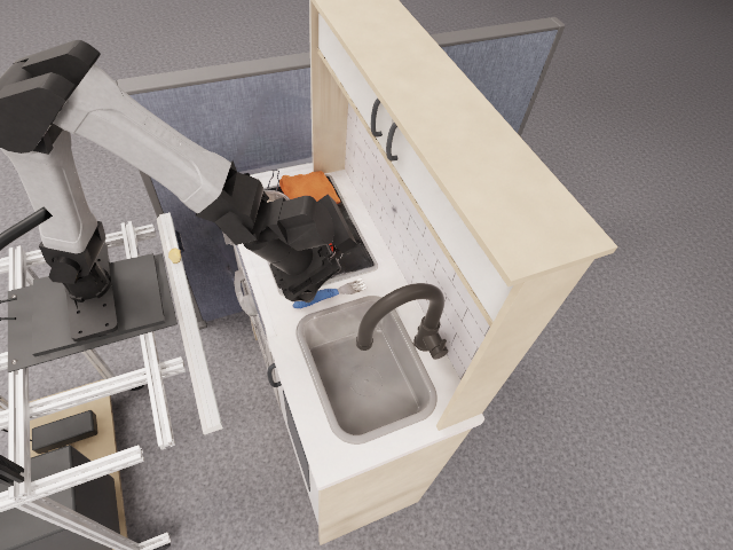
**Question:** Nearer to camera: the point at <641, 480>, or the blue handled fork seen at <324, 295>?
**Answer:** The blue handled fork seen at <324, 295> is closer to the camera.

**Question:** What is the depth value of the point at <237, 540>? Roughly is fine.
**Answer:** Roughly 1.2 m.

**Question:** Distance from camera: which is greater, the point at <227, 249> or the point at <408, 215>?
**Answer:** The farther one is the point at <227, 249>.

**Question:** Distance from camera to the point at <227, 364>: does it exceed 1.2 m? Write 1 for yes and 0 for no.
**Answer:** 1

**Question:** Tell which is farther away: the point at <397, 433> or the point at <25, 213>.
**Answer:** the point at <25, 213>

